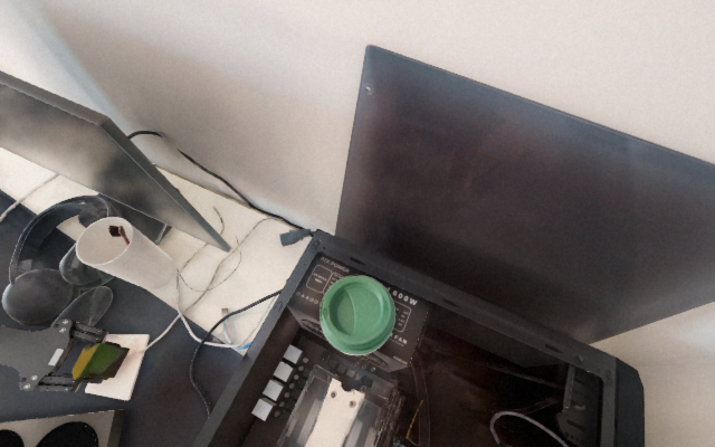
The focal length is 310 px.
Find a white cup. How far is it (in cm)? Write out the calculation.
Pixel: (153, 268)
Edge pixels: (117, 277), (137, 229)
Apparent span = √((137 − 117)² + (277 − 229)²) = 52 px
Actual span ≈ 7.7 cm
Depth = focal length × actual span ÷ apparent span = 310 × 7.7 ÷ 52 = 45.9 cm
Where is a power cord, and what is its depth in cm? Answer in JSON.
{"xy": [298, 236], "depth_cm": 58.1}
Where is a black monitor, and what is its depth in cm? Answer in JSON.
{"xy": [104, 165], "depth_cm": 35.6}
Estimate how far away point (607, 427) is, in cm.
28.1
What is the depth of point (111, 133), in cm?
25.3
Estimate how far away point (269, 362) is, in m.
0.39
